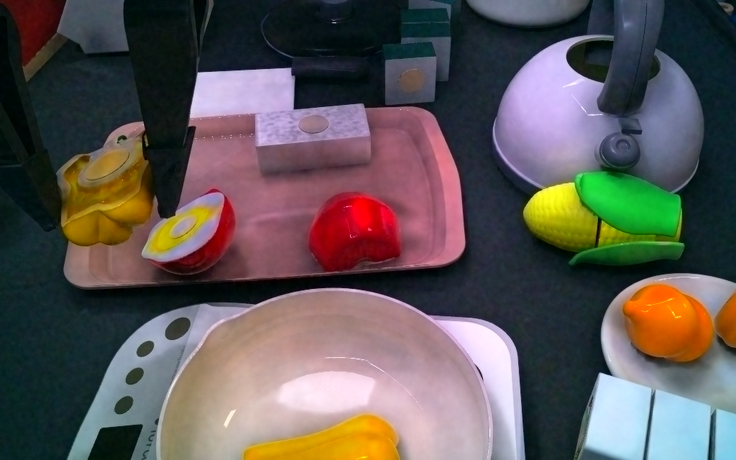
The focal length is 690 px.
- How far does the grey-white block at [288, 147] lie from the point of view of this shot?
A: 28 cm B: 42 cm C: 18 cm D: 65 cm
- B
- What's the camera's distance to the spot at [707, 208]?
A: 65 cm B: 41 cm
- B
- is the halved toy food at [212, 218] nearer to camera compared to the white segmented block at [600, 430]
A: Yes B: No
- B
